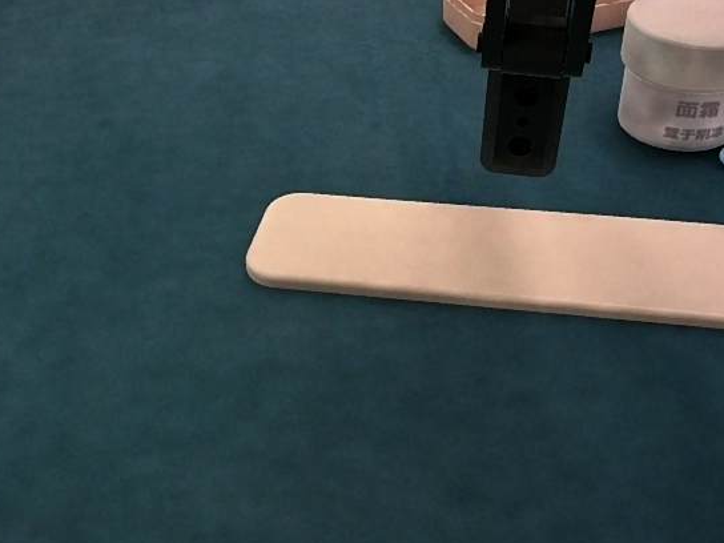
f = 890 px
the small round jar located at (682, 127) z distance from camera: 13.7in
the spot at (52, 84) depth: 16.5in
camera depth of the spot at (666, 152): 14.1in
